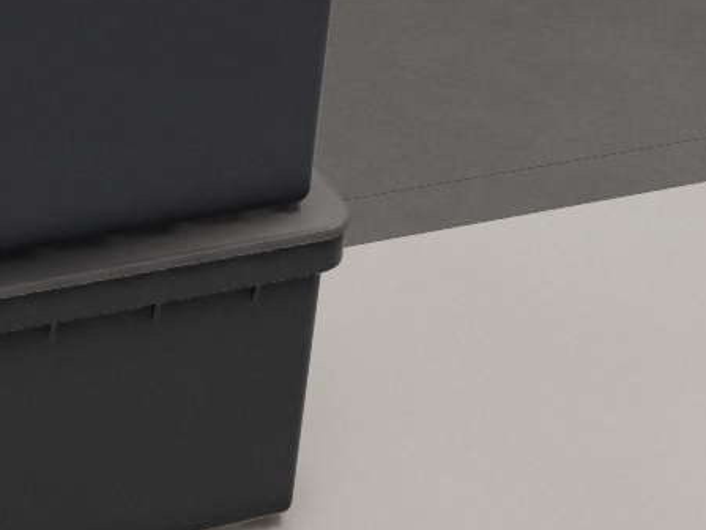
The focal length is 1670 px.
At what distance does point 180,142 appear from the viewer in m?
0.504

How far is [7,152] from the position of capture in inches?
18.87

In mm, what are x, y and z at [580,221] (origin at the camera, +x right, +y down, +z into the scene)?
(108, -20, 805)

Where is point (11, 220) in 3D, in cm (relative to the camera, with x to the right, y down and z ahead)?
(-10.1, -1.3, 49.3)

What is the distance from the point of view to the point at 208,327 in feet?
1.778

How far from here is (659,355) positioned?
0.717 metres

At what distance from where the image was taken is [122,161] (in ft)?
1.635

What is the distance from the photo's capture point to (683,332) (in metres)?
0.733

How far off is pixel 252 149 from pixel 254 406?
0.328ft

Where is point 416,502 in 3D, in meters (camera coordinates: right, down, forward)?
(0.024, 0.089, 0.626)

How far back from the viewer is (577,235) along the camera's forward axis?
0.794 metres

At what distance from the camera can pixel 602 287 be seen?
758mm

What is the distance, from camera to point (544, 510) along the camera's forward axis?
62.7 cm
